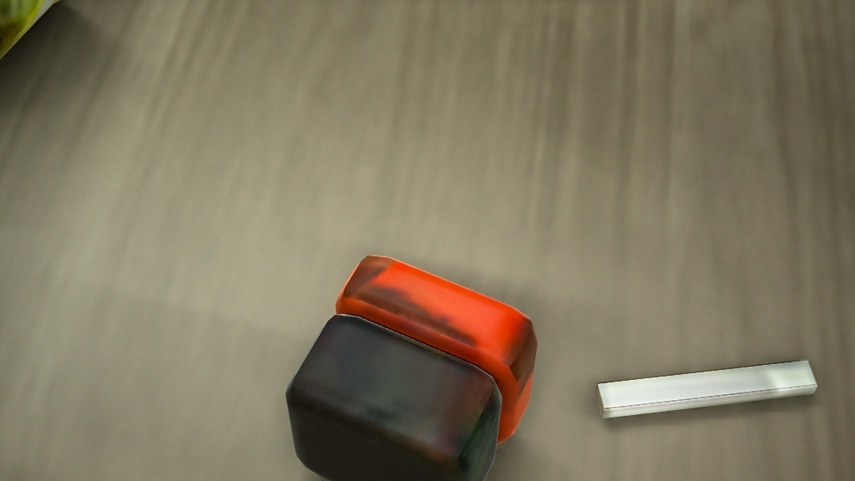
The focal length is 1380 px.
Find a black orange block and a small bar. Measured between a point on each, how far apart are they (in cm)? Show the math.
Black orange block: pixel (381, 406), depth: about 30.8 cm
Small bar: pixel (766, 377), depth: about 37.1 cm
Offset in the image plane: about 10.2 cm
Depth offset = 37.1 - 30.8 = 6.3 cm
Total distance = sqrt(offset in the image plane^2 + depth offset^2) = sqrt(10.2^2 + 6.3^2) = 12.0 cm
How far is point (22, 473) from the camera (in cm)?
35.5
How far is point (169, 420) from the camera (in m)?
0.365
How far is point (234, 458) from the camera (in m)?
0.359
